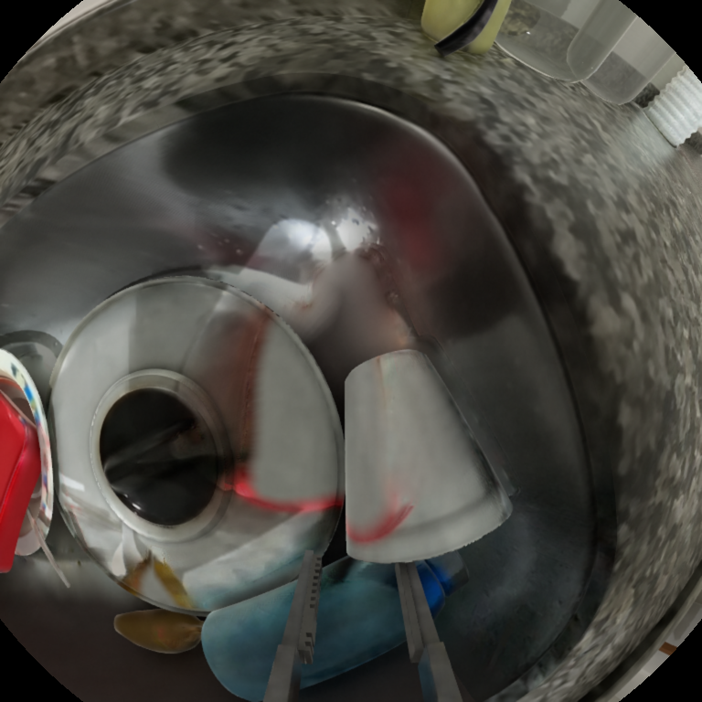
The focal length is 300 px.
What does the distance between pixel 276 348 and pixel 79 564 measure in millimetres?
267

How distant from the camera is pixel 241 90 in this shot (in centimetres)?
9.8

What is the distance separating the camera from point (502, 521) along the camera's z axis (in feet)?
0.35

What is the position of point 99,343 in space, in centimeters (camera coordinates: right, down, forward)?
(-16.4, -0.5, 15.1)

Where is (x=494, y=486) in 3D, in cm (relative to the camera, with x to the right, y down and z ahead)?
(6.5, 6.2, 11.9)

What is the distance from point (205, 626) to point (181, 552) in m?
0.05

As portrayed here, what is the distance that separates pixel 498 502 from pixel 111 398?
0.21m

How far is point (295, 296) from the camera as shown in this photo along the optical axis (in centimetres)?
20.4

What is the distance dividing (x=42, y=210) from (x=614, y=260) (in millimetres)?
286

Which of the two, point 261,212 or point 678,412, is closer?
point 678,412

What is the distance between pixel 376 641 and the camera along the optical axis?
3.96 inches

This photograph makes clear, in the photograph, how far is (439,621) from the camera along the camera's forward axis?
12.8cm

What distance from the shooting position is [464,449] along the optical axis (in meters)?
0.13

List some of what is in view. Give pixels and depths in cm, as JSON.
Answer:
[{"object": "white plastic cup", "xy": [420, 500], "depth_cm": 11.0}]

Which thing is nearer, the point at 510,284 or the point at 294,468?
the point at 510,284

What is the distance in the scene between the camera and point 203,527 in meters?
0.13

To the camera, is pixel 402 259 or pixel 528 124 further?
pixel 402 259

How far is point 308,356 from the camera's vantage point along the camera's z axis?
16.9 cm
